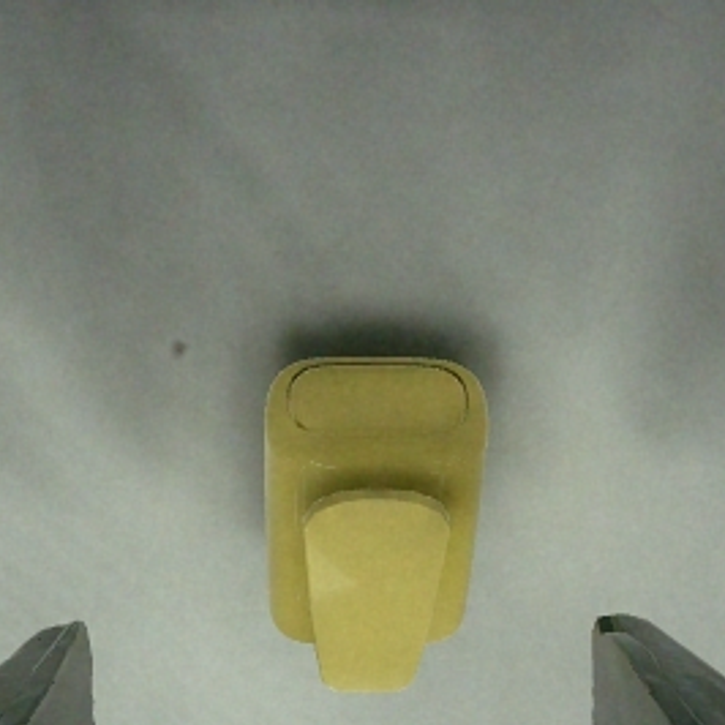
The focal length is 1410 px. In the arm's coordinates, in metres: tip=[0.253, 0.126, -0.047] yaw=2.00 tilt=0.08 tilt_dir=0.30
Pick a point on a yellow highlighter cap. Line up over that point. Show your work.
Yellow highlighter cap: at (355, 511)
Spot straight below the gripper: (342, 549)
Offset right in the picture ≈ 0.001 m
Offset up in the picture ≈ 0.007 m
Picture right, in the arm's axes = (cos(yaw), sin(yaw)) = (cos(2.00), sin(2.00)) = (-0.416, 0.909)
Picture up, in the arm's axes = (-sin(yaw), cos(yaw)) = (-0.909, -0.416)
Move = offset right × picture right + offset up × picture up = 0.001 × (-0.416, 0.909) + 0.007 × (-0.909, -0.416) = (-0.007, -0.002) m
Target = tip + move = (0.253, 0.126) + (-0.007, -0.002) = (0.246, 0.124) m
Distance to move = √((-0.007)² + (-0.002)²) = 0.007 m
Already lined up (within 0.02 m)? 0.007 < 0.02, so yes
